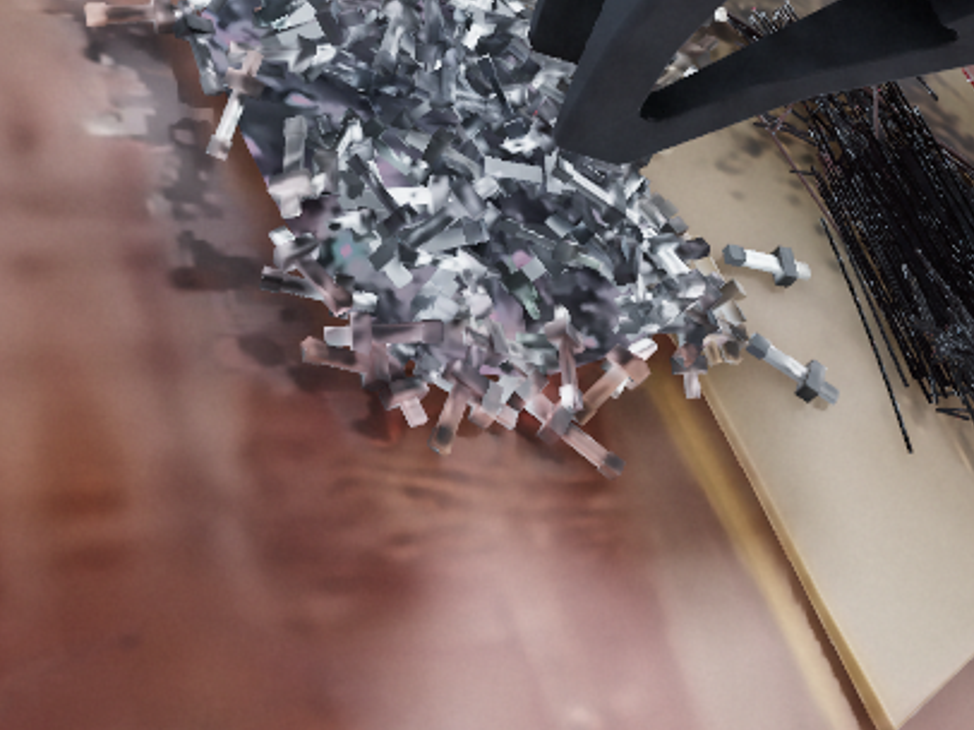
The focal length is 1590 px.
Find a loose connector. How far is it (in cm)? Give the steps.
Position in the image: (809, 390)
Edges: (758, 333), (835, 403)
Span in the image = sqrt((835 - 758)**2 + (403 - 333)**2) = 104 px
Actual span ~ 2.0 cm
Distance from the camera = focal length * actual span / span in the image = 1590 * 2.0 / 104 = 30.6 cm
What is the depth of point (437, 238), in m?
0.278
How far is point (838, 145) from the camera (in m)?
0.359
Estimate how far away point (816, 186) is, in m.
0.345
